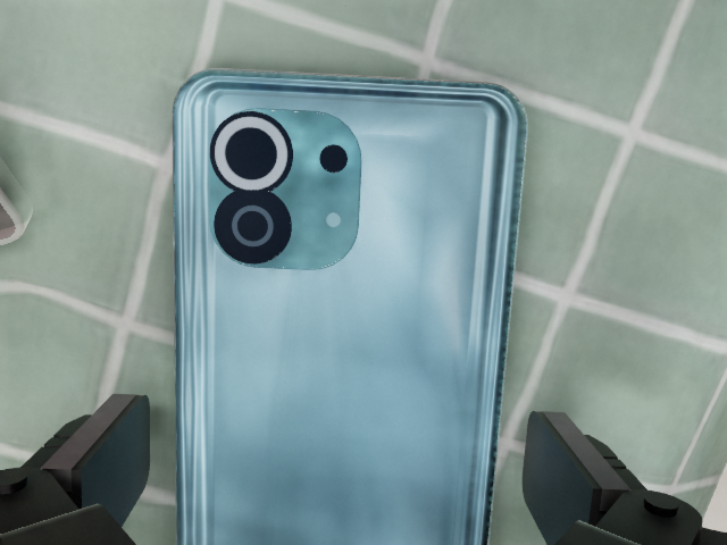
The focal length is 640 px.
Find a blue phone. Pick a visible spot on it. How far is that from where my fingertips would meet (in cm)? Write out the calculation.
Where the fingertips would meet: at (339, 431), depth ≈ 15.0 cm
Blue phone: at (298, 340), depth ≈ 14.1 cm
Forward = object depth - fingertip depth = 14.1 - 15.0 = -0.9 cm
Right of the fingertips ≈ -0.9 cm
Down from the fingertips ≈ -2.3 cm
Distance = √(forward² + right² + down²) = √((-0.9)² + (-0.9)² + (-2.3)²) = 2.6 cm
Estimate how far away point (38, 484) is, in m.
0.10
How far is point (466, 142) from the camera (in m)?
0.13
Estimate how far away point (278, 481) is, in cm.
14.7
